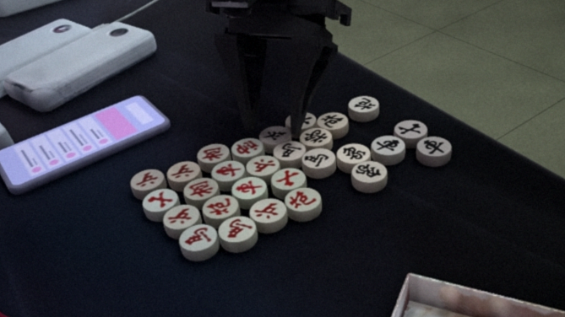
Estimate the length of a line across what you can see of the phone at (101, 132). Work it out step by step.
Real size ~ 14.2 cm
Opposite edges: (1, 176), (157, 109)
Size in pixels = sqrt((157 - 1)**2 + (176 - 109)**2) = 170 px
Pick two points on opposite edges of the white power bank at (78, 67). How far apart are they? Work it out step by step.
Real size ~ 15.3 cm
Opposite edges: (15, 99), (150, 32)
Size in pixels = sqrt((150 - 15)**2 + (99 - 32)**2) = 151 px
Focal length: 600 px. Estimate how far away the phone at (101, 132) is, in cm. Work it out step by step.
Distance from the camera = focal length * real size / size in pixels = 600 * 14.2 / 170 = 50.1 cm
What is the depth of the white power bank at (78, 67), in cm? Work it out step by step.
Distance from the camera = focal length * real size / size in pixels = 600 * 15.3 / 151 = 60.8 cm
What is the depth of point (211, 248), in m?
0.403
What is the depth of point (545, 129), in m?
1.721
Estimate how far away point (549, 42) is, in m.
2.111
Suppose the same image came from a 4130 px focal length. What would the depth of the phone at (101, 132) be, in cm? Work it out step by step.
Distance from the camera = focal length * real size / size in pixels = 4130 * 14.2 / 170 = 345.0 cm
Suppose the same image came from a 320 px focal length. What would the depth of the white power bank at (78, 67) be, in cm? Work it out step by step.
Distance from the camera = focal length * real size / size in pixels = 320 * 15.3 / 151 = 32.4 cm
